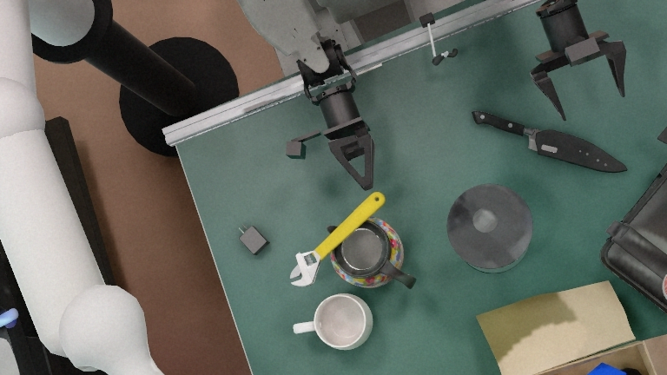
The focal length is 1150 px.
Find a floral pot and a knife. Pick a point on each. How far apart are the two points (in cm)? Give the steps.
Floral pot: at (365, 263), depth ≈ 195.3 cm
Knife: at (542, 141), depth ≈ 193.2 cm
Offset across the image ≈ 36.1 cm
Depth offset = 195.3 - 193.2 = 2.1 cm
Total distance = sqrt(offset across the image^2 + depth offset^2) = sqrt(36.1^2 + 2.1^2) = 36.2 cm
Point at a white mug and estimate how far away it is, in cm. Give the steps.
Location: (350, 315)
Opposite edges: (326, 344), (345, 293)
Apparent size = sqrt((345 - 326)^2 + (344 - 293)^2) = 54 px
Physical size ≈ 8.8 cm
Depth = focal length * physical size / apparent size = 1150 * 8.8 / 54 = 187.4 cm
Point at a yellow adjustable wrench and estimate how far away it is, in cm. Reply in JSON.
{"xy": [307, 269], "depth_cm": 183.3}
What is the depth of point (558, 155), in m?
1.925
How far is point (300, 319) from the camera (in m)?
1.967
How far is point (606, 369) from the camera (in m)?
1.791
